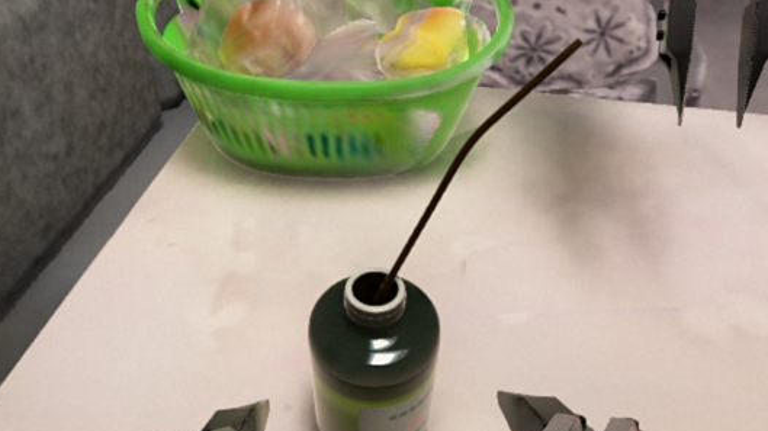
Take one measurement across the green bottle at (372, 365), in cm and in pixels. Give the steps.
True size ≈ 5.5 cm
Endpoints: (311, 365), (436, 365)
Size in the image = 436 − 311 = 125 px
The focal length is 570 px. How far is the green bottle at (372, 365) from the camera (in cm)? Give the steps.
Distance from the camera = focal length × true size / size in the image = 570 × 5.5 / 125 = 25.1 cm
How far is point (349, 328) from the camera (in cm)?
24.0
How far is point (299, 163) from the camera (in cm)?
43.2
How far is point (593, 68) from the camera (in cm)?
107.1
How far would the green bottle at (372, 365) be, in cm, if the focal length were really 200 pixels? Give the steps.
Distance from the camera = focal length × true size / size in the image = 200 × 5.5 / 125 = 8.8 cm
